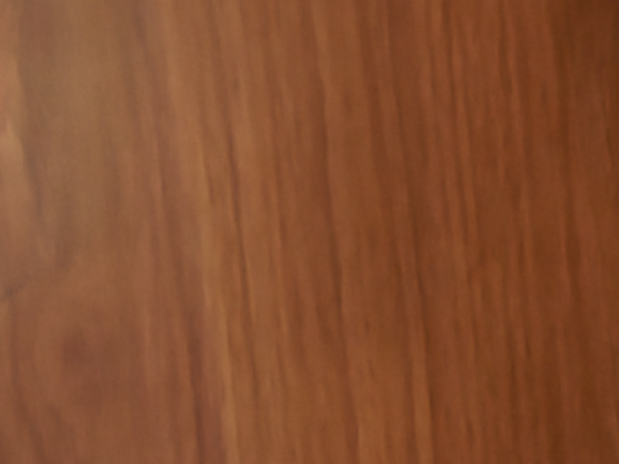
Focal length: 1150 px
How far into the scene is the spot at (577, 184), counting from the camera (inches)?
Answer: 9.3 inches.
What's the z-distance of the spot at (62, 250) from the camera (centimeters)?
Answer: 24.5 centimeters.
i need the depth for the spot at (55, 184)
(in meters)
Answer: 0.244 meters.
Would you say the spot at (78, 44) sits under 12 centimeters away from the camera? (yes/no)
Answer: No.
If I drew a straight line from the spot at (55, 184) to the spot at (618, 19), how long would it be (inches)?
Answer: 4.7 inches.
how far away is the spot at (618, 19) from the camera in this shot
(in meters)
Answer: 0.230 meters.
